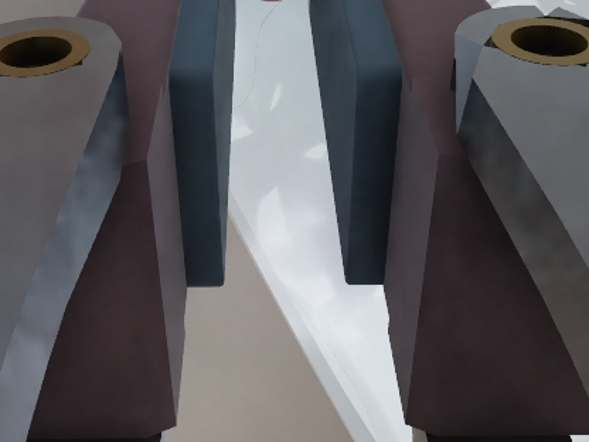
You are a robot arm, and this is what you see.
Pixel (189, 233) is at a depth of 6.3 cm.
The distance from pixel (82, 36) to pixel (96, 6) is 1.7 cm.
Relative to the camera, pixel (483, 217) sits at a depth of 4.6 cm.
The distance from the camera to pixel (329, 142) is 8.1 cm.
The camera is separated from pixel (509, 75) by 4.2 cm.
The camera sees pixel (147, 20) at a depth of 6.0 cm.
